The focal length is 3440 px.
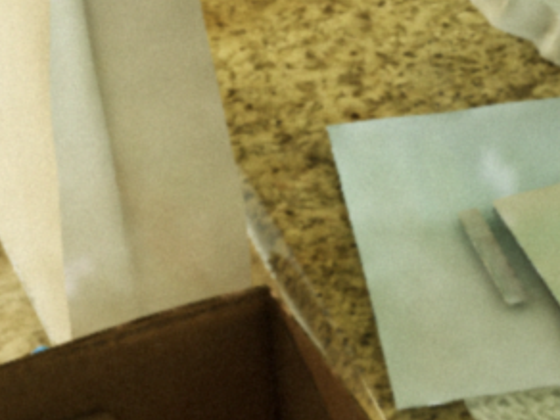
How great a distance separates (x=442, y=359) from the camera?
2106mm

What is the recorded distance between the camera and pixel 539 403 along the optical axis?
2.07m

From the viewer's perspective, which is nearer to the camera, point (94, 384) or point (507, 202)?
point (94, 384)

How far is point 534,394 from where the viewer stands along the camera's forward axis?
81.69 inches

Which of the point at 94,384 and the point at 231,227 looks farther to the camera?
the point at 231,227

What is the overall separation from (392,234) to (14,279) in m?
0.34

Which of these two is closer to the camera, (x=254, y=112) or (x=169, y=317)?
(x=169, y=317)

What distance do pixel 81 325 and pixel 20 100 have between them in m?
0.15

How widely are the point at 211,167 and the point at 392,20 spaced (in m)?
0.29

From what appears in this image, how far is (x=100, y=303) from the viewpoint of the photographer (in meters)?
2.24

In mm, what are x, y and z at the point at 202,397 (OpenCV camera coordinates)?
(-45, 108, 1974)

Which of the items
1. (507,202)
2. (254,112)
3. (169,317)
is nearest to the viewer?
(169,317)

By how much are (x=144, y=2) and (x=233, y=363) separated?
276mm

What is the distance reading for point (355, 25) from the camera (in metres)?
2.45

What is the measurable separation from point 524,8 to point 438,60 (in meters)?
0.07

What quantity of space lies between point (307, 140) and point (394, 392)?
0.30 m

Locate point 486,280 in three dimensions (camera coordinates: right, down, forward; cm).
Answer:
(13.0, 4.5, 217.0)

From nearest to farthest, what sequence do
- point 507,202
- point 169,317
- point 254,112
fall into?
point 169,317 < point 507,202 < point 254,112

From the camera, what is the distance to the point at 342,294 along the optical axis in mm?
2184

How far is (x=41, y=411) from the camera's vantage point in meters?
1.93

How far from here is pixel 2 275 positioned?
8.001ft

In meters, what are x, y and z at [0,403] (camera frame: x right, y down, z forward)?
(-0.156, 0.108, 1.919)

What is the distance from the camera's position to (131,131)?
2.19 meters
